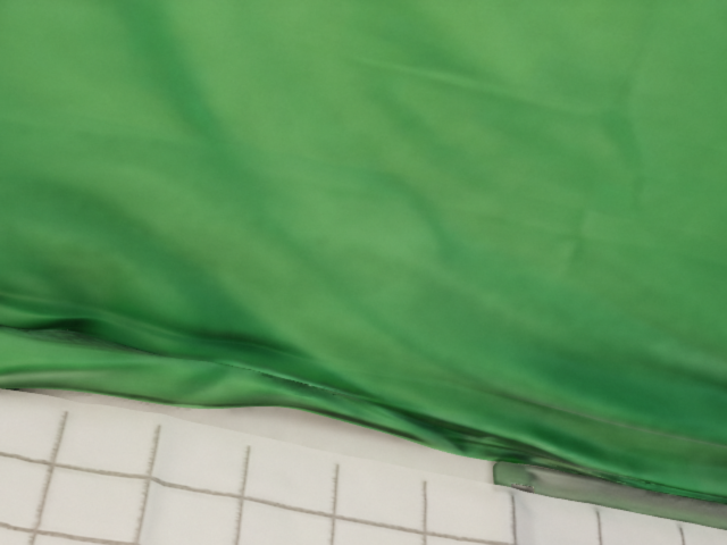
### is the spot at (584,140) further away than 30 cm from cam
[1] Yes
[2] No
[1] Yes

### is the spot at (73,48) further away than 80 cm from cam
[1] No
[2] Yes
[1] No

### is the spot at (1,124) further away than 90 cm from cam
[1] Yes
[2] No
[2] No

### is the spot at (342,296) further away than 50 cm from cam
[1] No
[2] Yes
[2] Yes

